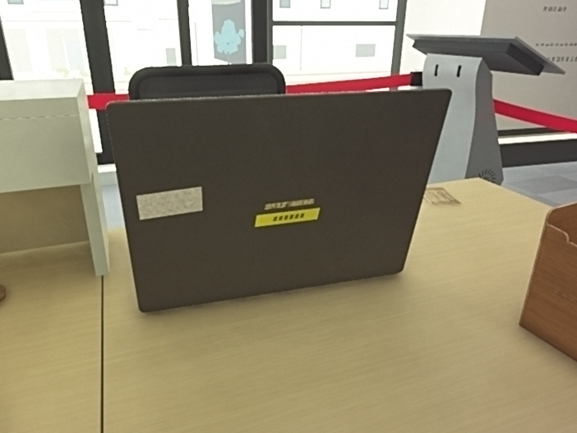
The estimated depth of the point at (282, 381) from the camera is 40.0cm.
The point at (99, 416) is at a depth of 36.0cm.
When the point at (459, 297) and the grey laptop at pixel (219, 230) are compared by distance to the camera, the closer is the grey laptop at pixel (219, 230).
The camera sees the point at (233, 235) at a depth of 45.5cm.
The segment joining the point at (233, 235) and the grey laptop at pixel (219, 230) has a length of 1.8cm.
